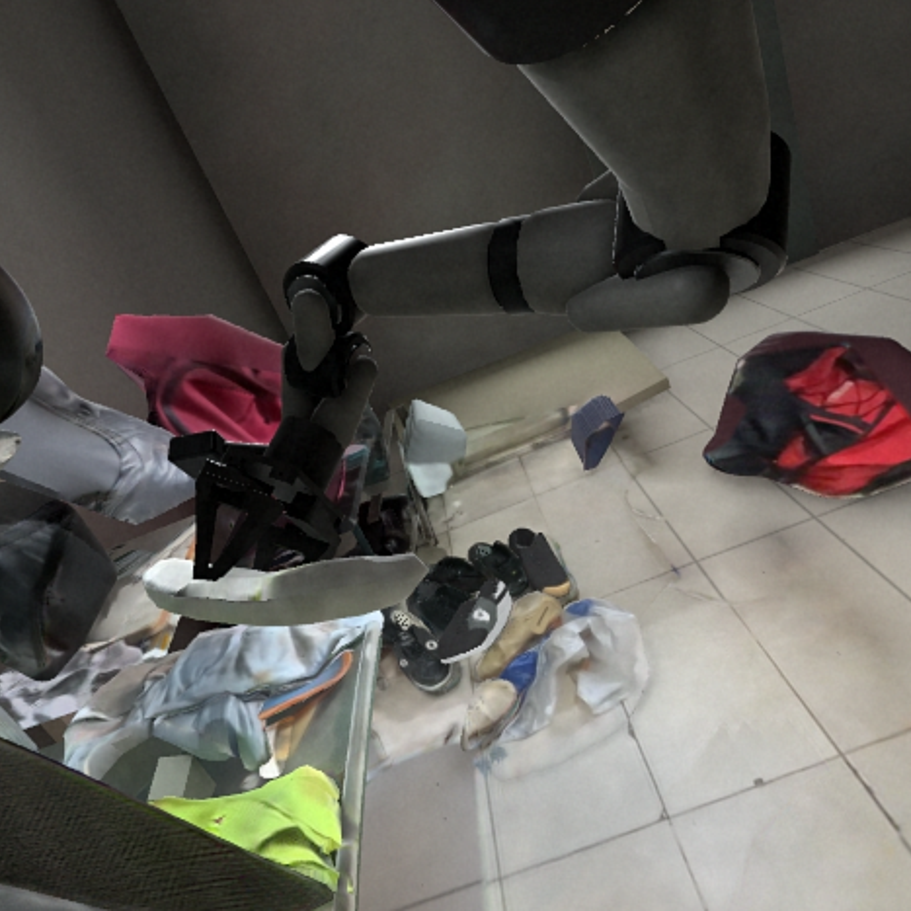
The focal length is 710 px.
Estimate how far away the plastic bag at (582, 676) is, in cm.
146.5
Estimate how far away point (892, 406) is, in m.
1.610
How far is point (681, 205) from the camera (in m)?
0.307
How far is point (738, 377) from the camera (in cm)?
202.6
